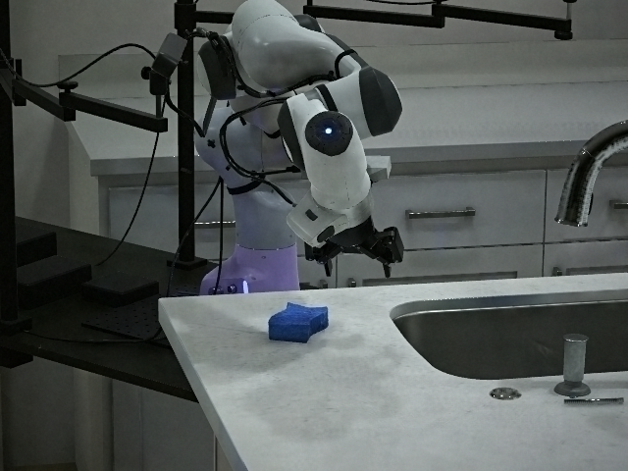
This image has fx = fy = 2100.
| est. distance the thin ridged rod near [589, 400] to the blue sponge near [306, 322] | 0.50m |
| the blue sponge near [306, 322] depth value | 3.25m |
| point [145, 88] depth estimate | 5.07m |
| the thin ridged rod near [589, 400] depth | 2.97m |
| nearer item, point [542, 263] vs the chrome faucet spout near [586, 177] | the chrome faucet spout near [586, 177] |
